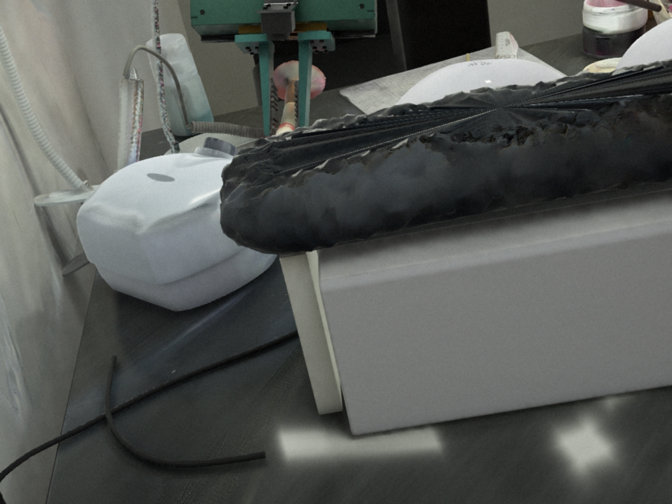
Prompt: At what distance from the camera does the grey coiled cable @ [248, 133] appear? Give it in m. Roughly is fine. Tell me briefly.
Response: It's roughly 0.83 m from the lens.

Prompt: How far does point [170, 164] lie from the point of view of this shot? Give it in m. Roughly is fine. Tell me briefly.
Response: Around 0.64 m.

Prompt: how far apart point [230, 448] and point [615, 447]
Give it in m. Roughly is fine. Tell me briefly.
Response: Somewhere around 0.21 m.

